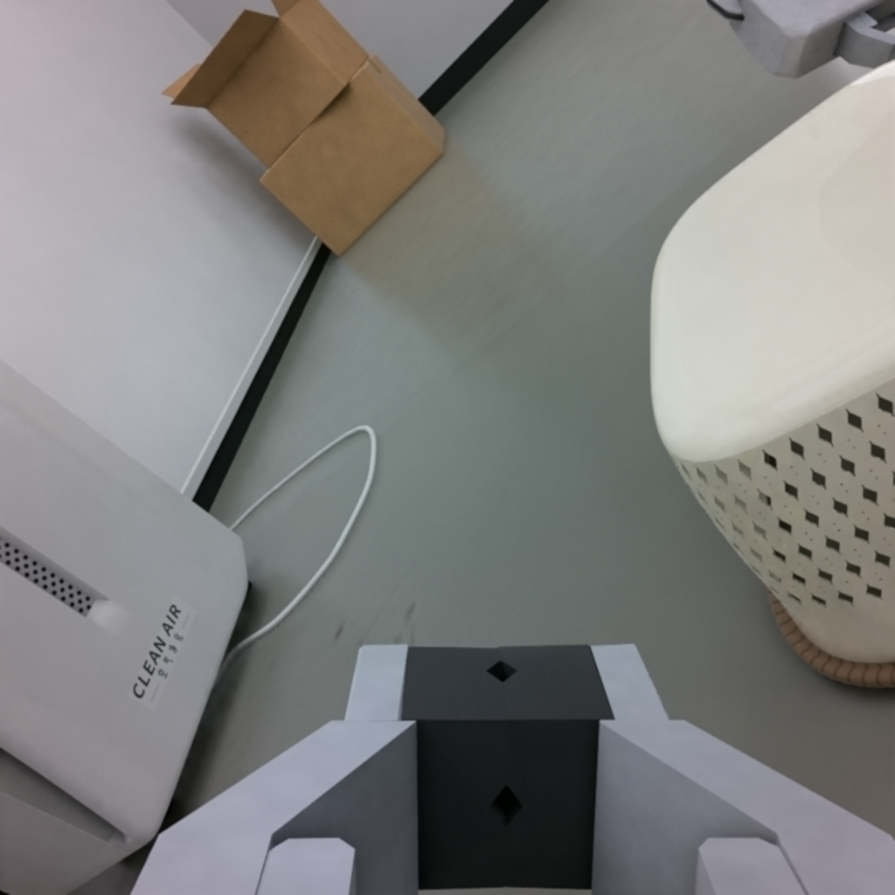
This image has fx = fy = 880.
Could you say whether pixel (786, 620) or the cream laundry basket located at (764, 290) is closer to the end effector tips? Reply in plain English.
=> It's the cream laundry basket located at (764, 290) that's closer.
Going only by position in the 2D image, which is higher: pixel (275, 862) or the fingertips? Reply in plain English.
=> In the 2D image, the fingertips appear higher than pixel (275, 862).
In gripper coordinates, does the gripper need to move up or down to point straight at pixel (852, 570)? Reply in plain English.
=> In the tool frame, pointing straight at pixel (852, 570) requires the gripper to move down.
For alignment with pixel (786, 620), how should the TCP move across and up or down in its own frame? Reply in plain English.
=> To line the gripper up with pixel (786, 620) in its own frame, it should move 6.8 inches to the right and 5.9 inches down.
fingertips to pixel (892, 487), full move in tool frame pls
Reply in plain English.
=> In the end effector's frame, the offset from the fingertips to pixel (892, 487) is 6.6 inches to the right, 1.9 inches down and 9.5 inches forward.
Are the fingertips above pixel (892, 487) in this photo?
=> No.
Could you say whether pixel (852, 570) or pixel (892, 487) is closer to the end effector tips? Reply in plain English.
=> It's pixel (892, 487) that's closer.
